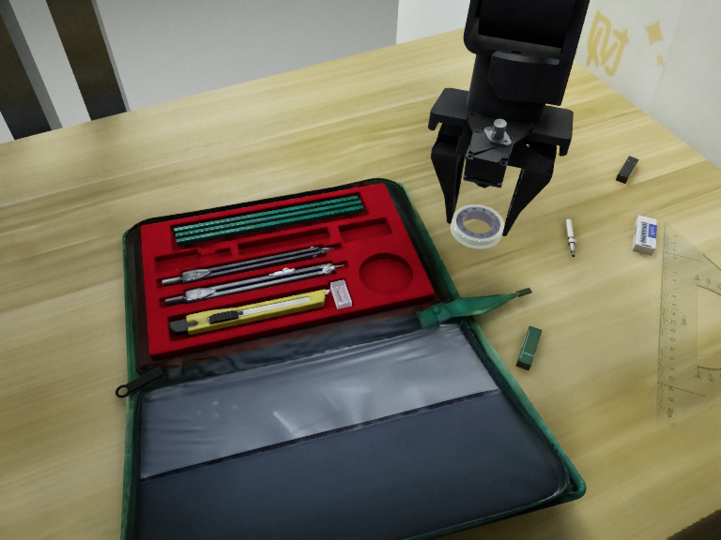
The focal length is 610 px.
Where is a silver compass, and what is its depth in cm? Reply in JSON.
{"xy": [196, 295], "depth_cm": 51.6}
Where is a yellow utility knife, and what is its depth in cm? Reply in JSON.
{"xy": [228, 319], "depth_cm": 50.0}
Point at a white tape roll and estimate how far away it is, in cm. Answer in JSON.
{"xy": [459, 230], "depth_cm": 50.6}
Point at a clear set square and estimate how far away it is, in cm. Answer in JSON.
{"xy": [674, 399], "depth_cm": 47.4}
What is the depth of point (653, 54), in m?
0.698
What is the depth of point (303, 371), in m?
0.473
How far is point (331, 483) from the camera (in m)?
0.393
